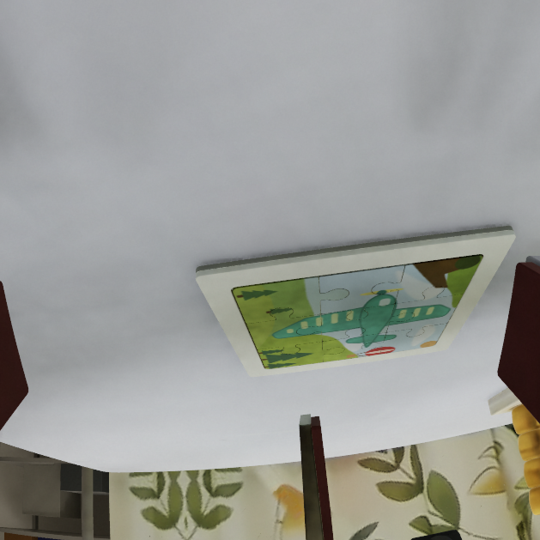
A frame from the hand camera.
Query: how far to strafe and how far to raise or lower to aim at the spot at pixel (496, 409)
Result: Right 221 millimeters, then down 194 millimeters.
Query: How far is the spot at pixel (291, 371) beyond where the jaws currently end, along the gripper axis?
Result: 131 millimeters.
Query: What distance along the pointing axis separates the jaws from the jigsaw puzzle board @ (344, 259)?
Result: 62 millimeters.
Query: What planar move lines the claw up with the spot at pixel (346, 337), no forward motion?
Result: Right 39 millimeters, then down 52 millimeters.
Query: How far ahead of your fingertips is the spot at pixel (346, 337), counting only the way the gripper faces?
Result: 105 millimeters.
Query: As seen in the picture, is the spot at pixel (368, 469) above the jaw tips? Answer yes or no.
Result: No.
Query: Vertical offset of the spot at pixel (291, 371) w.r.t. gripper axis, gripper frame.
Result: Down 84 millimeters.
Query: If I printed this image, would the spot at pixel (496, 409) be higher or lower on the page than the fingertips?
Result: Lower.
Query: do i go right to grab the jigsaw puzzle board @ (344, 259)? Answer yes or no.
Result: Yes.
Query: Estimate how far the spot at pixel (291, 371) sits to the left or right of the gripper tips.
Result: Right 18 millimeters.
